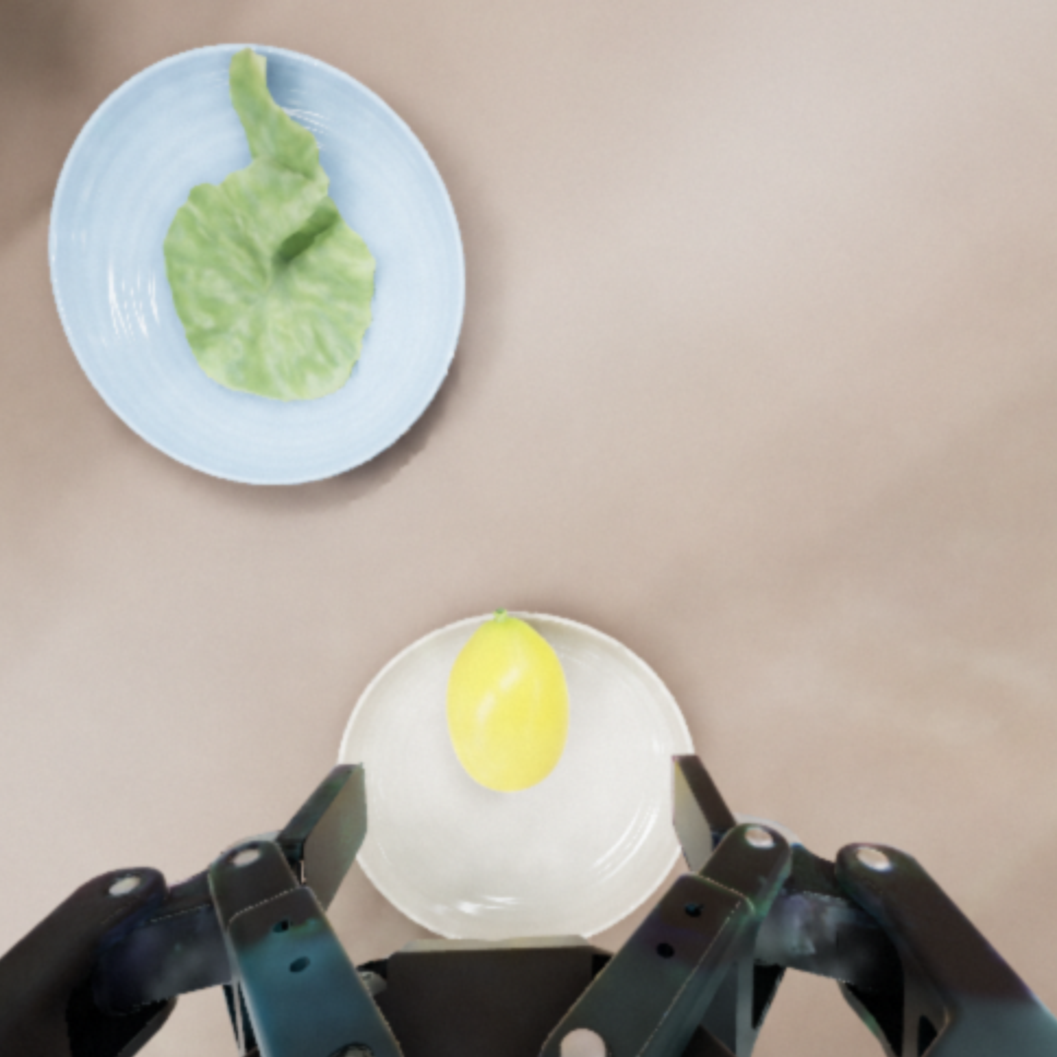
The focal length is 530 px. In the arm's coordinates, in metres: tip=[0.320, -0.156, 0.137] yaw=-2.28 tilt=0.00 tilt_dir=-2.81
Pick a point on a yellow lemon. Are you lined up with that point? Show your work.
Yellow lemon: pixel (483, 693)
Going straight down, the gripper lands at: (534, 681)
Offset right in the image ≈ -0.023 m
Offset up in the image ≈ -0.004 m
Image right, in the arm's axes = (cos(yaw), sin(yaw)) = (cos(-2.28), sin(-2.28)) = (-0.651, -0.759)
Image up, in the arm's axes = (-sin(yaw), cos(yaw)) = (0.759, -0.651)
Move = offset right × image right + offset up × image up = -0.023 × (-0.651, -0.759) + (-0.004) × (0.759, -0.651) = (0.012, 0.020) m
Target = tip + move = (0.320, -0.156) + (0.012, 0.020) = (0.332, -0.136) m
Length of the move = √(0.012² + 0.020²) = 0.023 m
Lined up (within 0.02 m)? 0.023 ≥ 0.02, so no
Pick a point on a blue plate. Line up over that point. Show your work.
Blue plate: pixel (99, 212)
Going straight down, the gripper lands at: (534, 681)
Offset right in the image ≈ -0.208 m
Offset up in the image ≈ 0.231 m
Image right, in the arm's axes = (cos(yaw), sin(yaw)) = (cos(-2.28), sin(-2.28)) = (-0.651, -0.759)
Image up, in the arm's axes = (-sin(yaw), cos(yaw)) = (0.759, -0.651)
Move = offset right × image right + offset up × image up = -0.208 × (-0.651, -0.759) + 0.231 × (0.759, -0.651) = (0.311, 0.007) m
Target = tip + move = (0.320, -0.156) + (0.311, 0.007) = (0.631, -0.149) m
Length of the move = √(0.311² + 0.007²) = 0.311 m
Lined up already (within 0.02 m)? 0.311 ≥ 0.02, so no
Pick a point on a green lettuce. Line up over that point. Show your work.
Green lettuce: pixel (280, 269)
Going straight down, the gripper lands at: (534, 681)
Offset right in the image ≈ -0.125 m
Offset up in the image ≈ 0.207 m
Image right, in the arm's axes = (cos(yaw), sin(yaw)) = (cos(-2.28), sin(-2.28)) = (-0.651, -0.759)
Image up, in the arm's axes = (-sin(yaw), cos(yaw)) = (0.759, -0.651)
Move = offset right × image right + offset up × image up = -0.125 × (-0.651, -0.759) + 0.207 × (0.759, -0.651) = (0.238, -0.040) m
Target = tip + move = (0.320, -0.156) + (0.238, -0.040) = (0.558, -0.196) m
Length of the move = √(0.238² + (-0.040)²) = 0.241 m
Lined up already (within 0.02 m)? 0.241 ≥ 0.02, so no
